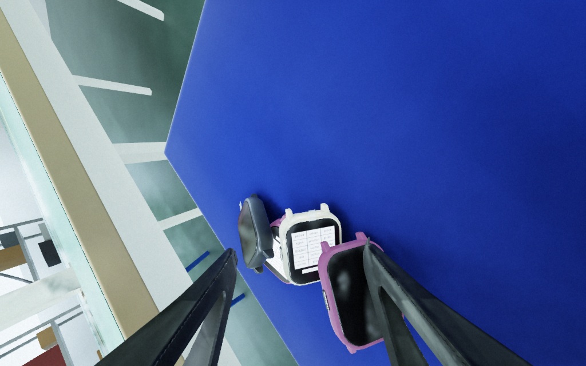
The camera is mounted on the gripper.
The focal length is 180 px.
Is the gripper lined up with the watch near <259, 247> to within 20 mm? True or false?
false
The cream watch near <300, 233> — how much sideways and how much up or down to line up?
right 1 mm, up 2 mm
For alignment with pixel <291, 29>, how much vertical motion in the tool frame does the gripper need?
up 109 mm
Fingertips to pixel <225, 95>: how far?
roughly 144 mm
